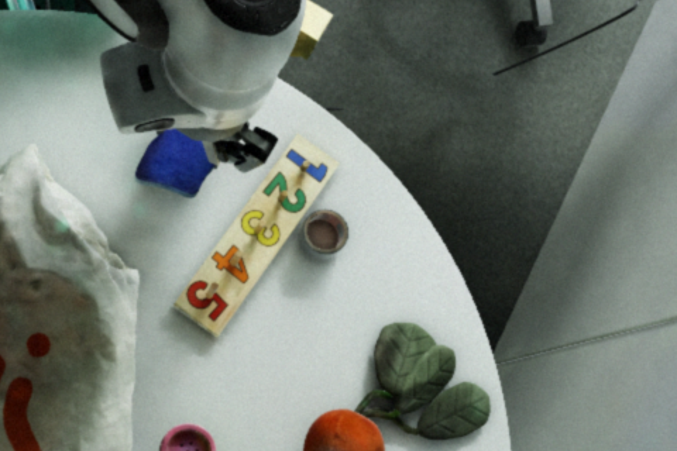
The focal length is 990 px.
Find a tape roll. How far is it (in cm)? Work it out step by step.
Location: (340, 226)
Endpoints: (304, 252), (341, 216)
Apparent span = √((341 − 304)² + (252 − 216)²) = 52 px
True span ≈ 5.1 cm
Distance = focal length × true span / apparent span = 990 × 5.1 / 52 = 97.1 cm
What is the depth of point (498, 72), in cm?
225.9
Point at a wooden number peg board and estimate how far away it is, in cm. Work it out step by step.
Location: (255, 251)
Endpoints: (194, 322), (318, 148)
Apparent span = √((318 − 194)² + (322 − 148)²) = 214 px
True span ≈ 21.8 cm
Distance = focal length × true span / apparent span = 990 × 21.8 / 214 = 100.9 cm
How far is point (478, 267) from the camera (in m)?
2.167
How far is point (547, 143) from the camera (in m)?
2.252
